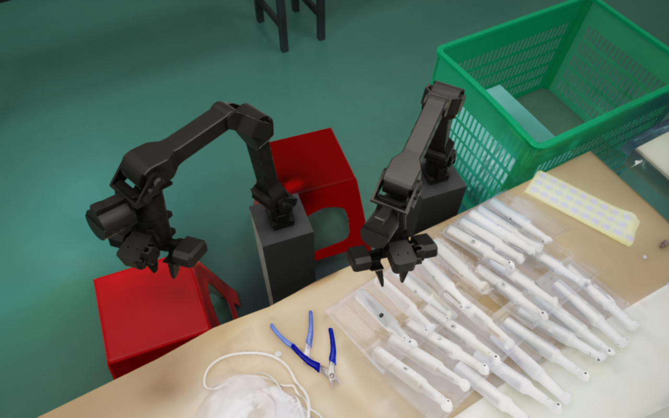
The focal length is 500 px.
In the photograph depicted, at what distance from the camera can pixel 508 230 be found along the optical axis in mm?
1242

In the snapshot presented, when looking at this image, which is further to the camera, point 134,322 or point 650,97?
point 650,97

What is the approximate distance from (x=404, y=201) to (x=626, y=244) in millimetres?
702

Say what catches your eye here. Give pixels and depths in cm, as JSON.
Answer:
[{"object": "green plastic crate", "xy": [648, 52], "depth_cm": 177.2}, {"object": "blue handled pliers", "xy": [330, 375], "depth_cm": 108.1}, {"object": "white tube", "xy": [410, 378], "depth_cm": 103.8}, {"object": "yellow sticker sheet", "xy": [567, 199], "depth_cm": 138.7}]

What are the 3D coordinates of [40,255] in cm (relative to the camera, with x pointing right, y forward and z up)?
(-125.8, 213.7, -19.8)

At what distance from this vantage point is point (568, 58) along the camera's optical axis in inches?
82.07

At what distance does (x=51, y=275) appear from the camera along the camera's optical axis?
208.0 centimetres

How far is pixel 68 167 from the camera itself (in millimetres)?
2432

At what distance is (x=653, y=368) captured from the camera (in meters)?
1.093

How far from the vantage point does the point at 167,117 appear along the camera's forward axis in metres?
2.651

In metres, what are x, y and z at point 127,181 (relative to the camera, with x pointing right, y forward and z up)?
(-0.991, 2.387, 0.134)

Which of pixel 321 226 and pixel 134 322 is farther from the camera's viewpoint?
pixel 321 226

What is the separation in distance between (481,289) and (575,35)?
54.90 inches

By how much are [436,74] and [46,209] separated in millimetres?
1820

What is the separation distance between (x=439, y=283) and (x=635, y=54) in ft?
4.270

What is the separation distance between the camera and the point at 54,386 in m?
1.809

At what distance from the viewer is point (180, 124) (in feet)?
8.592

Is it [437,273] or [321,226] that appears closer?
[437,273]
